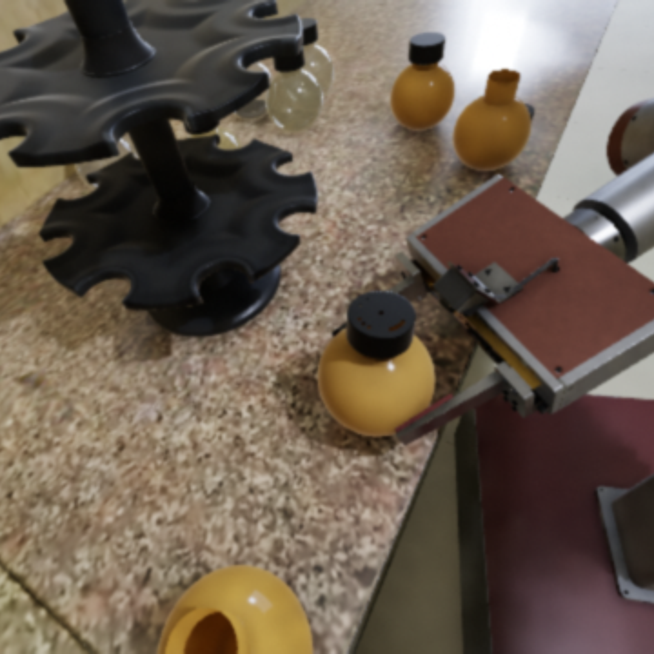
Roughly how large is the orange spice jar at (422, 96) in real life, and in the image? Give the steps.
Physical span ≈ 7.7 cm
Opposite edges: (391, 96), (453, 96)
Span in pixels = 453 - 391 = 62 px
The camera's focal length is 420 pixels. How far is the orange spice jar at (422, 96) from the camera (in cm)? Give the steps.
Distance from the camera = focal length · physical span / span in pixels = 420 · 7.7 / 62 = 52.2 cm
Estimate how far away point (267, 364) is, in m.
0.378
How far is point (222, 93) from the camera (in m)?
0.224
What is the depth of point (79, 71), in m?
0.278
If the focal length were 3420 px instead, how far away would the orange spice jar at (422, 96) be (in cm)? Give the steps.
Distance from the camera = focal length · physical span / span in pixels = 3420 · 7.7 / 62 = 424.7 cm
